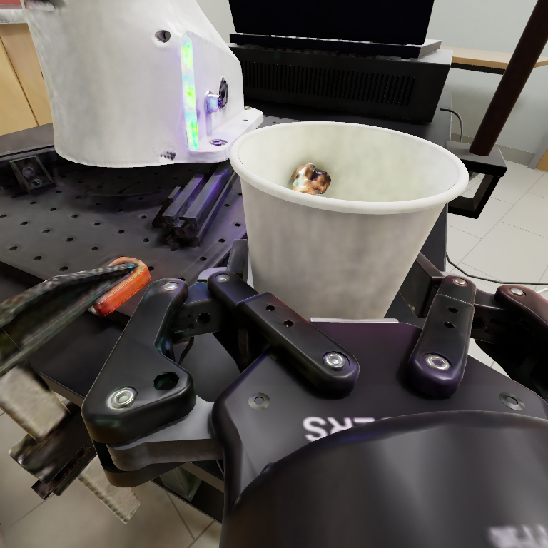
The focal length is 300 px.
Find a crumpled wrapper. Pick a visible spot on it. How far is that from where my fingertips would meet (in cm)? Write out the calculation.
Where the fingertips would meet: pixel (318, 249), depth ≈ 17.1 cm
Crumpled wrapper: pixel (302, 177), depth ≈ 14.8 cm
Ahead = object depth - fingertip depth = 14.8 - 17.1 = -2.3 cm
Right of the fingertips ≈ -1.1 cm
Down from the fingertips ≈ -3.3 cm
Total distance = sqrt(ahead^2 + right^2 + down^2) = sqrt((-2.3)^2 + (-1.1)^2 + (-3.3)^2) = 4.2 cm
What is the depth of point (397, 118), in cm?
59.1
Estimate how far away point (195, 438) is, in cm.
7.0
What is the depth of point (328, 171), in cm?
16.3
